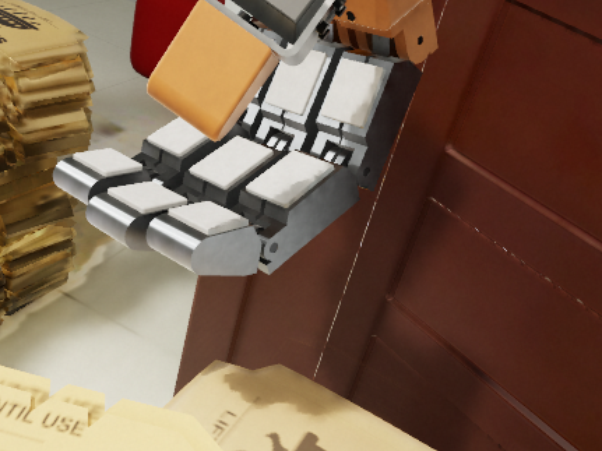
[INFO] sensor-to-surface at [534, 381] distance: 673 millimetres
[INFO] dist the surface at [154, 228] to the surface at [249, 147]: 77 millimetres
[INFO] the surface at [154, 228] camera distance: 263 millimetres
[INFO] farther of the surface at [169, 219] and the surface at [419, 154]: the surface at [419, 154]
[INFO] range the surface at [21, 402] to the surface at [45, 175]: 1093 millimetres
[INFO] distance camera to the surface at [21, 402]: 219 millimetres
